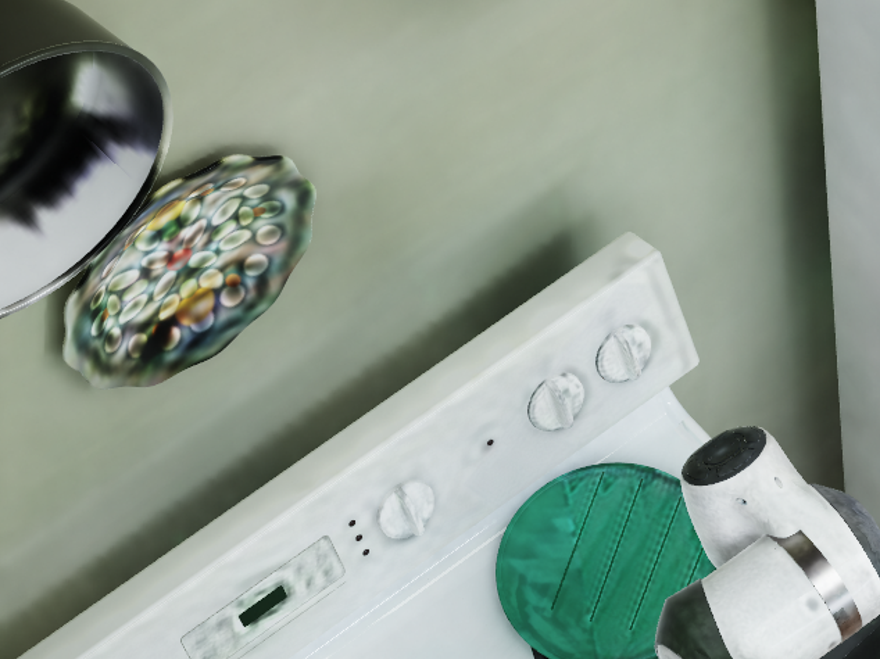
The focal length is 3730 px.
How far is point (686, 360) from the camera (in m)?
3.146
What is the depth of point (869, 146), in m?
3.153
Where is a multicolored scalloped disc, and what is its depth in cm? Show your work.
Pixel: (170, 303)
Endpoints: (84, 377), (295, 167)
Size in the image = √((295 − 84)² + (377 − 167)²) = 298 px
Physical size ≈ 22.5 cm
Distance = focal length × physical size / size in the image = 3730 × 22.5 / 298 = 281.6 cm
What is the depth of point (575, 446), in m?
3.114
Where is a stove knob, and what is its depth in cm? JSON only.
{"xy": [399, 502], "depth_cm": 301.2}
